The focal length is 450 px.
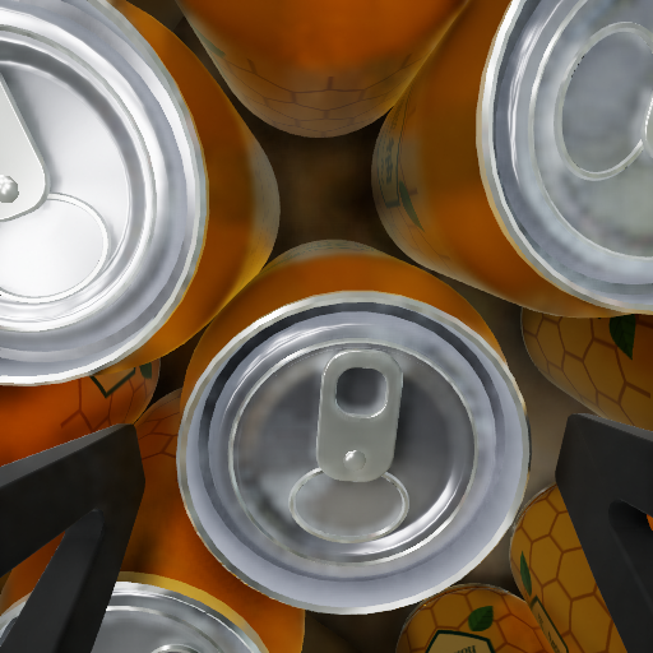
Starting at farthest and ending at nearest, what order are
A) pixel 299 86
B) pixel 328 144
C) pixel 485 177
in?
pixel 328 144
pixel 299 86
pixel 485 177

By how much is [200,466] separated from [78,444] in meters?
0.020

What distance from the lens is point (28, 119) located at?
6.3 cm

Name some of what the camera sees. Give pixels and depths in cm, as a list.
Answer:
- gold can [392, 425]: 7.3 cm

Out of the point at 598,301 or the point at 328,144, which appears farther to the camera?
the point at 328,144

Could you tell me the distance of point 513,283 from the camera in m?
0.077

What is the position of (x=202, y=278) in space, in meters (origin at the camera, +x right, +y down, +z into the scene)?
(-0.020, -0.008, 0.071)

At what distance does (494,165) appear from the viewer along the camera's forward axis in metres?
0.062

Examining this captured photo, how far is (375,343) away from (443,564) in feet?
0.141

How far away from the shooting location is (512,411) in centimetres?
7.2

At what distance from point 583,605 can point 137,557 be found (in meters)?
0.130

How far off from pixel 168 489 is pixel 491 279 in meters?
0.077

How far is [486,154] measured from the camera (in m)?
0.061

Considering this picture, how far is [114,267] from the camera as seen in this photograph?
2.66 inches

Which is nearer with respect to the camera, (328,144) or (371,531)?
(371,531)

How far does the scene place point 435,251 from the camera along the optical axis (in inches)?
3.80

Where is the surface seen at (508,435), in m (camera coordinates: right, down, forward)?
(0.031, 0.018, 0.076)

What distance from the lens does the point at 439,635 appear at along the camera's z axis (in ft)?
0.549
